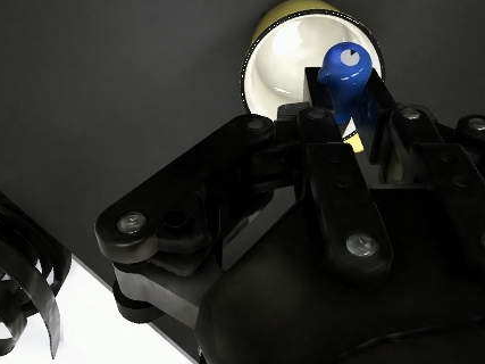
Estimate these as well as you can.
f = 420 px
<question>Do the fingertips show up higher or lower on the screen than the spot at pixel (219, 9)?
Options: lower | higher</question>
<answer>lower</answer>
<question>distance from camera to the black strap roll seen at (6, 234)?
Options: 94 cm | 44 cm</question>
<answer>44 cm</answer>
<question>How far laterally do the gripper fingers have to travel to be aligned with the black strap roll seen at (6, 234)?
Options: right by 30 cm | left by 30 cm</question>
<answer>left by 30 cm</answer>
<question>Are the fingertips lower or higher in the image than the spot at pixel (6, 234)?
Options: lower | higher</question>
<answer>higher</answer>
